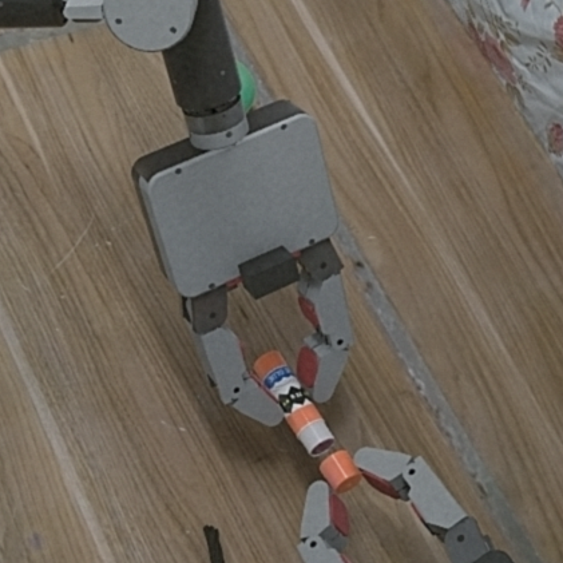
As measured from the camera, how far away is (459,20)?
155.1cm

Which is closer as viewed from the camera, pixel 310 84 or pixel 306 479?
pixel 306 479

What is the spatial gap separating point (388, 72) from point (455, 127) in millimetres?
94

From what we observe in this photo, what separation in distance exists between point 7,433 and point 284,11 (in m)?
0.569

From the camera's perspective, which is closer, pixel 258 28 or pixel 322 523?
pixel 322 523

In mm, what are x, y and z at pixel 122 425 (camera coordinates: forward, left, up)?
(1246, 144, -131)

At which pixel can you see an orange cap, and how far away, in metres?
[339, 479], 1.134 metres

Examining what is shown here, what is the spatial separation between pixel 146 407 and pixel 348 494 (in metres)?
0.202

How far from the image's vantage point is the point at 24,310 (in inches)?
49.84

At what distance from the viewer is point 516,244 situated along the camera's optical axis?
1444 mm

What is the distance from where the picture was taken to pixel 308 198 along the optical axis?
108.1 centimetres

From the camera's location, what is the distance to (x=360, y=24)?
1511mm

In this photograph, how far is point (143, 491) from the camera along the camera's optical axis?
1227 millimetres

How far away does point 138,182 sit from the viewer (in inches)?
40.77

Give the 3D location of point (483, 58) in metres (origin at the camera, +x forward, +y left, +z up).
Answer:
(1.537, -0.226, 0.251)

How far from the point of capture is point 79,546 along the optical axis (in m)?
1.191

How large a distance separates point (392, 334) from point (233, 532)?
26.1 centimetres
